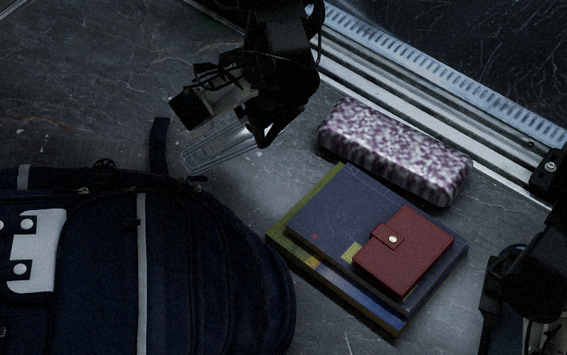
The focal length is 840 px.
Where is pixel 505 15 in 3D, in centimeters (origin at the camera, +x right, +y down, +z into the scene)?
(33.2, -24.2, 125.4)

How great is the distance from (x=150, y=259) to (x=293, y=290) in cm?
16.7

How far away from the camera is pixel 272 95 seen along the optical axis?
848 mm

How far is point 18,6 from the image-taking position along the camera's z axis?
1.290 m

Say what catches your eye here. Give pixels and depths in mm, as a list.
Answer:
- clear plastic case [211, 151]: 1006 mm
- mottled purple-white box [430, 163]: 1057 mm
- dark blue book [335, 239]: 1000 mm
- red notebook [404, 265]: 966 mm

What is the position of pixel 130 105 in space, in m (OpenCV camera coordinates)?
(-0.211, -0.099, 1.156)

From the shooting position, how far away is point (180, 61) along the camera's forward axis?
47.44 inches

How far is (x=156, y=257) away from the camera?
93.3 centimetres

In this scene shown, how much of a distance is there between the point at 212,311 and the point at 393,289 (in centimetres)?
20.5

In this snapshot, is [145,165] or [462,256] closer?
[462,256]

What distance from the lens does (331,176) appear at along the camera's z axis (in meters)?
1.073

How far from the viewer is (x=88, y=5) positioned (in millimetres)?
1270

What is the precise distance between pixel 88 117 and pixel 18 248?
247 mm

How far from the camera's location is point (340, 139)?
1.081 meters

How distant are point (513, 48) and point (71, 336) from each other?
737 mm

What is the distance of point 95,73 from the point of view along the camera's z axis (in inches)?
46.85

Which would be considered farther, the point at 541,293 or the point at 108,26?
the point at 108,26

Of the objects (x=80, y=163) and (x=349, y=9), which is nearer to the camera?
(x=80, y=163)
